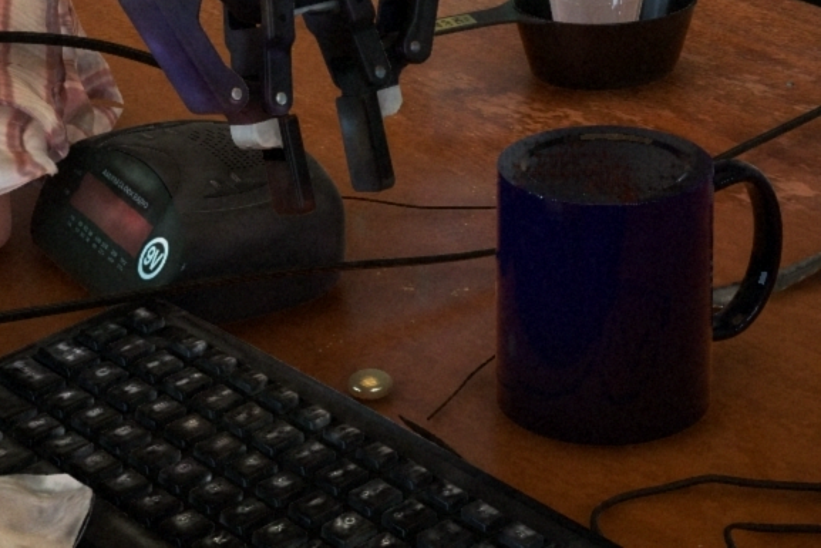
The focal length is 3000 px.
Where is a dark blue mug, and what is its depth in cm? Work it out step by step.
Pixel: (565, 246)
Edges: (638, 128), (638, 444)
Size in the image = 444 − 128 = 316 px
Real size ≈ 12.0 cm
Depth = focal length × real size ÷ size in the image = 3000 × 12.0 ÷ 316 = 113.9 cm
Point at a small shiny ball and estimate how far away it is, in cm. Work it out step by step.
Pixel: (374, 387)
Edges: (347, 383), (392, 383)
Size in the image = 392 − 347 = 45 px
Real size ≈ 1.7 cm
Depth = focal length × real size ÷ size in the image = 3000 × 1.7 ÷ 45 = 113.3 cm
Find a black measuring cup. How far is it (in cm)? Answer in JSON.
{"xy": [562, 57], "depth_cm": 145.5}
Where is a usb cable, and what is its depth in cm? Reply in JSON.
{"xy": [760, 483], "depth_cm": 106.9}
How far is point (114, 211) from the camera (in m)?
1.243
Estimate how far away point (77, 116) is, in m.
1.335
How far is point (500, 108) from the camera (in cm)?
144.6
